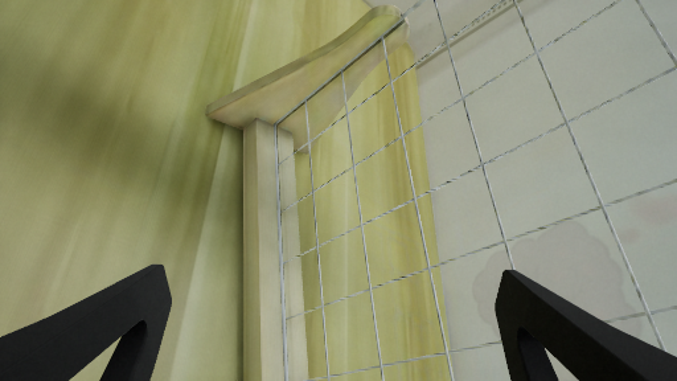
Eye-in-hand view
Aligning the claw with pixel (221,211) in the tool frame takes 11 cm to the left and 13 cm down.
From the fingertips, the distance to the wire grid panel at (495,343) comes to 15 cm.
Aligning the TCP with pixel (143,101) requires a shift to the left.
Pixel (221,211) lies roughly 30 cm from the fingertips.
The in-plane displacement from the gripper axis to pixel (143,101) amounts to 18 cm to the left and 4 cm down.
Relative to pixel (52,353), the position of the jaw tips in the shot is higher.
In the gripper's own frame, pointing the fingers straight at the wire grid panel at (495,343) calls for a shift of 8 cm to the right and 10 cm down.
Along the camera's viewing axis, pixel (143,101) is 38 cm out.
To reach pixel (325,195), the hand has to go left.
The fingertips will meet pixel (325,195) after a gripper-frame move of 2 cm to the left, 17 cm down and 35 cm forward.
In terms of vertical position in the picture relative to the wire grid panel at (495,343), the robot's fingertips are further up.
